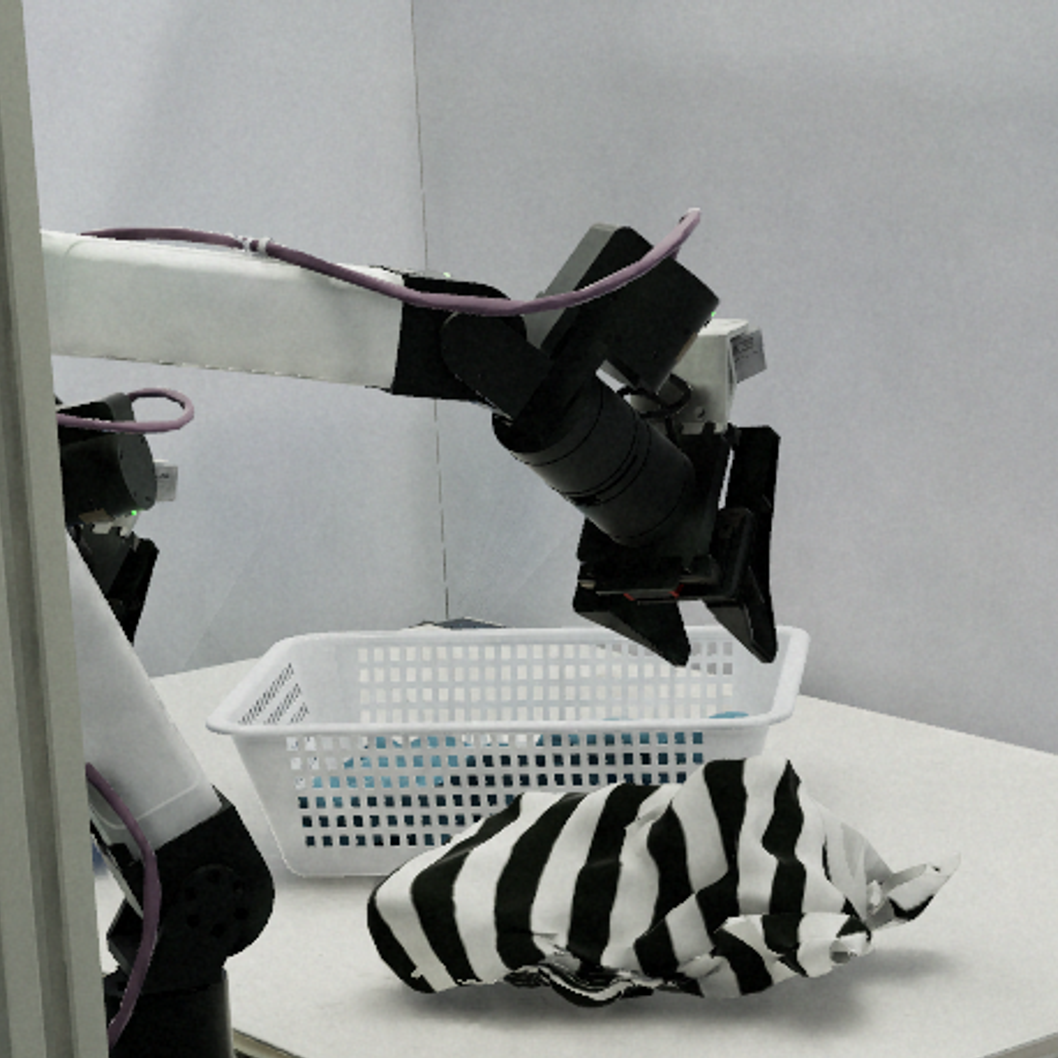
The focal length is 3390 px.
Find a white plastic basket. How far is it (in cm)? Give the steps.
Location: (282, 751)
Opposite edges: (240, 755), (764, 745)
Size in the image = √((764 − 240)² + (755 − 745)²) = 524 px
Physical size ≈ 31.4 cm
Depth = focal length × physical size ÷ size in the image = 3390 × 31.4 ÷ 524 = 203.1 cm
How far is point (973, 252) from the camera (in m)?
2.343
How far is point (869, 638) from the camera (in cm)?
249.8
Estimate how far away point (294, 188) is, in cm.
274.9
